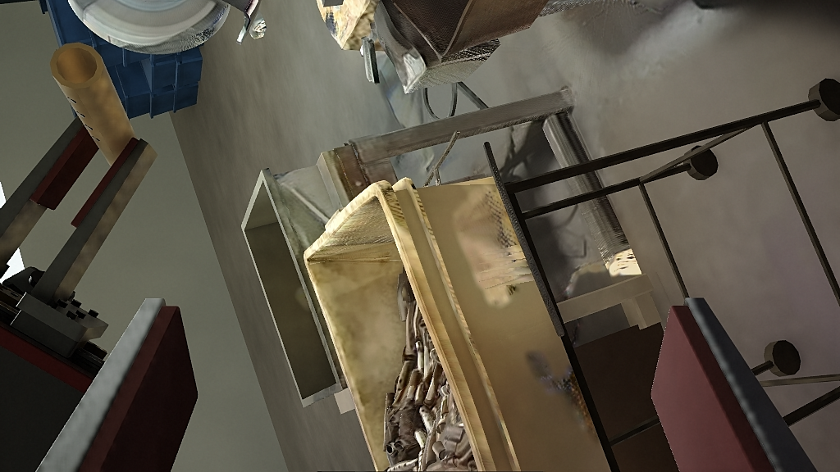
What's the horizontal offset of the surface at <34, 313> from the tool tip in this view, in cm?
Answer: left 14.3 centimeters
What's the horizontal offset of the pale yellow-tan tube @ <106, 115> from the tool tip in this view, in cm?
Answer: left 10.9 centimeters
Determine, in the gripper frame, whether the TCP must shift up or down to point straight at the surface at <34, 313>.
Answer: down
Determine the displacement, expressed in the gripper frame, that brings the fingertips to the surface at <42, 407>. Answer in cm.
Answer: left 13.8 centimeters, down 9.7 centimeters, forward 8.3 centimeters
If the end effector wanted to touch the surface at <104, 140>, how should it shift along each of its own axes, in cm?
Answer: left 11.9 centimeters, down 1.8 centimeters, forward 14.2 centimeters
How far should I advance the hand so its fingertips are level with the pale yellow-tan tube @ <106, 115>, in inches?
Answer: 4.9 inches
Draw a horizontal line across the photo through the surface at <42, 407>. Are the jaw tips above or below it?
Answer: above
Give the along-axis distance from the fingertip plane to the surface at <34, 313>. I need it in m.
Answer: 0.104 meters
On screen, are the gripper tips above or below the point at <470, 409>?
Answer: above
